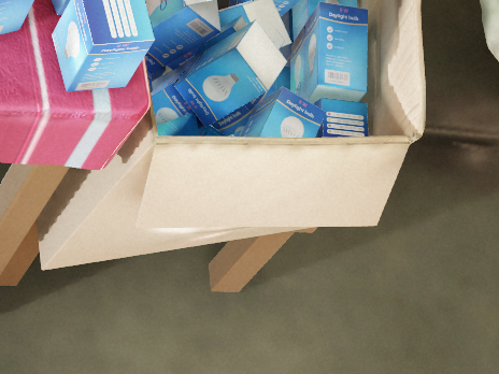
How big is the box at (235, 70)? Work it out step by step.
True size ≈ 13.0 cm
Edges: (186, 101), (275, 46)
Apparent size = √((275 − 186)² + (101 − 46)²) = 105 px
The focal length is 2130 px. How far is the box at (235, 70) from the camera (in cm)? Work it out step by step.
Depth = focal length × true size / apparent size = 2130 × 13.0 / 105 = 263.7 cm
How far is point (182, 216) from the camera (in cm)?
243.8
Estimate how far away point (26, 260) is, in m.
2.894
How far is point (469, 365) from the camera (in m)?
3.208
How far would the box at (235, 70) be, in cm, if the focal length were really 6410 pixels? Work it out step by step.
Depth = focal length × true size / apparent size = 6410 × 13.0 / 105 = 793.6 cm
